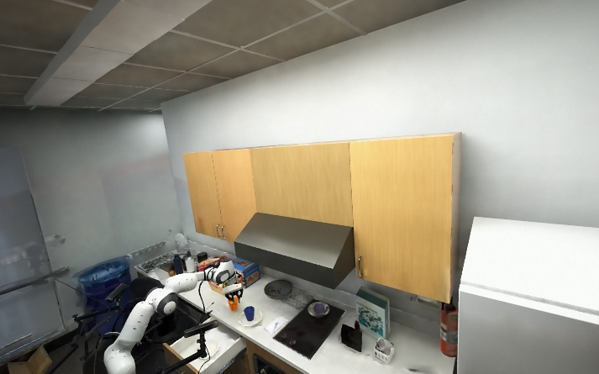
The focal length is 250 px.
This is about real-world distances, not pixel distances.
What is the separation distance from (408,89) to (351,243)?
91.4 cm

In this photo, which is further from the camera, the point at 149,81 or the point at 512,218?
the point at 149,81

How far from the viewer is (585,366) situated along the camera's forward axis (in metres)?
0.626

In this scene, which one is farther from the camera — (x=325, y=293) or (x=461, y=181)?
(x=325, y=293)

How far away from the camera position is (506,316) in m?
0.701

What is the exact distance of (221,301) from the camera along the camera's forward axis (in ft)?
7.099

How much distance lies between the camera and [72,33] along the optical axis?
3.678 ft

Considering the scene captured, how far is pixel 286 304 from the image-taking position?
6.740 feet

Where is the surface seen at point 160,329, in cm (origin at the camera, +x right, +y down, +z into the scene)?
(-164.2, 167.4, 298.4)

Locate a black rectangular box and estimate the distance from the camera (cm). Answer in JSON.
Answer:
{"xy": [354, 334], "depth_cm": 160.0}

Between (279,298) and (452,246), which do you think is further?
(279,298)

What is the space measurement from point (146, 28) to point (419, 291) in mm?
1685

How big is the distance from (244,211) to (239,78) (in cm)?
116.0

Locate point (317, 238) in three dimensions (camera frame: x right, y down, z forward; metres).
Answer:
(0.100, 0.284, 1.423)

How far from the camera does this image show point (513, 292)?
73.1 cm

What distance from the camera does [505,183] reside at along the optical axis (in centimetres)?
127.4

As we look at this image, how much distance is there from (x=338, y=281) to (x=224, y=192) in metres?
1.173

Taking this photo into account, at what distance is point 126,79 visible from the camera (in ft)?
6.304

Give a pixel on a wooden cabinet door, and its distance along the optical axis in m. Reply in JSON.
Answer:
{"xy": [205, 171], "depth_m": 2.137}
